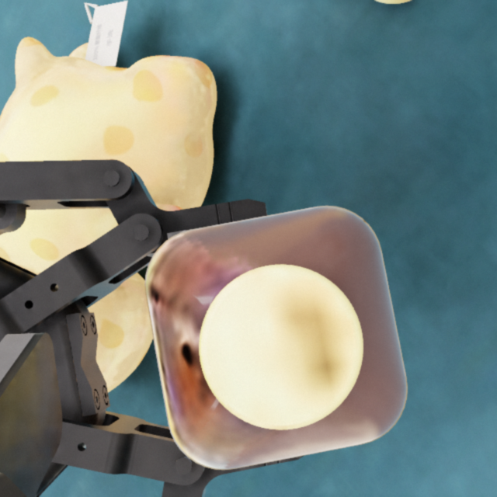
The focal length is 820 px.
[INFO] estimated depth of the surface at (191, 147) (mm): 423
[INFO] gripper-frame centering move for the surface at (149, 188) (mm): 67 to the left / 28 down
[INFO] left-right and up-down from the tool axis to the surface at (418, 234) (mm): 64 to the right / 43 down
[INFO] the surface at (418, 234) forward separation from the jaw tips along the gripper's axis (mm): 229
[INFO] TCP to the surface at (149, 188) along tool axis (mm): 261
